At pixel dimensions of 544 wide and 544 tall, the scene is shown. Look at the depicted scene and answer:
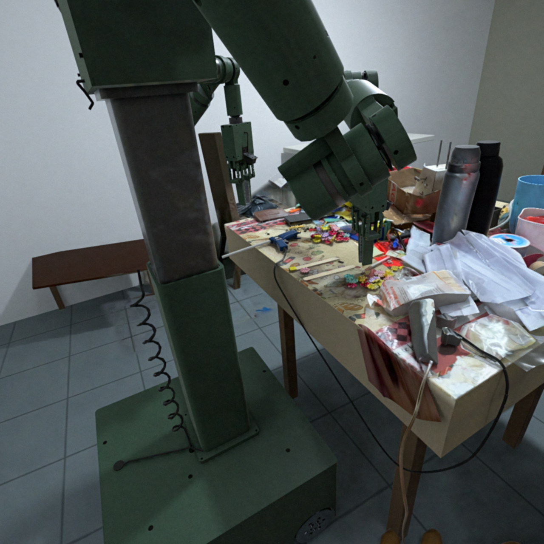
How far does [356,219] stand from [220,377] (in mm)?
503

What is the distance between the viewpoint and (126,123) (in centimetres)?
53.9

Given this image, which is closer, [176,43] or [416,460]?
[176,43]

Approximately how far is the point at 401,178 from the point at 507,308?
1.954ft

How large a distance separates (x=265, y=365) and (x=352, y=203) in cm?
71.4

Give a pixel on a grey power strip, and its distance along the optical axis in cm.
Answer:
(426, 336), 51.2 cm

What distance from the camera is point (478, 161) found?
28.58 inches

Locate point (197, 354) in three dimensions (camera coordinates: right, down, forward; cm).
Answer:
(-17.3, 19.0, 77.3)

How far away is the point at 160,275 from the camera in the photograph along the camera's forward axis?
2.203 ft

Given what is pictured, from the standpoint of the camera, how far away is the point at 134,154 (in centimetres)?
56.2

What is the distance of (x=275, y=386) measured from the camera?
111.9cm

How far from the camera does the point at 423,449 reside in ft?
2.57

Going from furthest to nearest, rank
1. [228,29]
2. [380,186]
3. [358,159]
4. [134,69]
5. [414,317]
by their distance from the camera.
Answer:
[380,186] → [414,317] → [134,69] → [358,159] → [228,29]

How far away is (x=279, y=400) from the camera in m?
1.07

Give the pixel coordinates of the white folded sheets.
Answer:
[471, 273]

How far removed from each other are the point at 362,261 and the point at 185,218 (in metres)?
0.40

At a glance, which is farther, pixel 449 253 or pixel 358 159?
pixel 449 253

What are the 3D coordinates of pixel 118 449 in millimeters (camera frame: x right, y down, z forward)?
(-440, 510, 959)

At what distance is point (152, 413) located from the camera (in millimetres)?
1062

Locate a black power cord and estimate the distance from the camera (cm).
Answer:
[457,465], 64.0 cm
